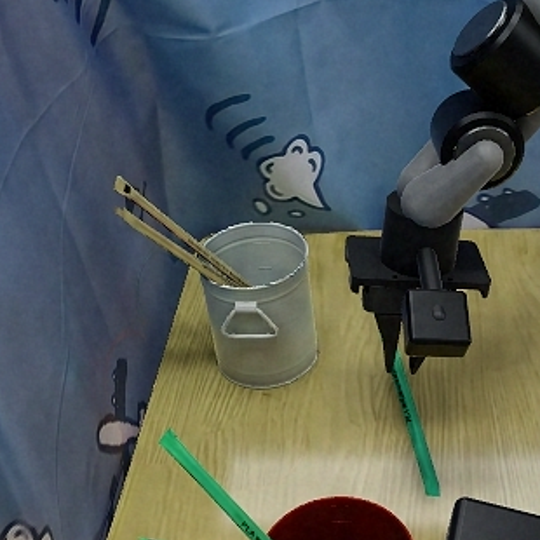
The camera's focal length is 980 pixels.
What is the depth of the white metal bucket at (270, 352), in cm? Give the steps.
True size ≈ 15.0 cm
Edge pixels: (249, 223), (267, 389)
Size in the image = √((267 − 249)² + (389 − 223)²) = 167 px
Depth = focal length × true size ÷ size in the image = 980 × 15.0 ÷ 167 = 88.0 cm
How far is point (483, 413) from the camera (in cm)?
82.8
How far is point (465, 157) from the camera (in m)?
0.65
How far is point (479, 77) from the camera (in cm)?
63.1
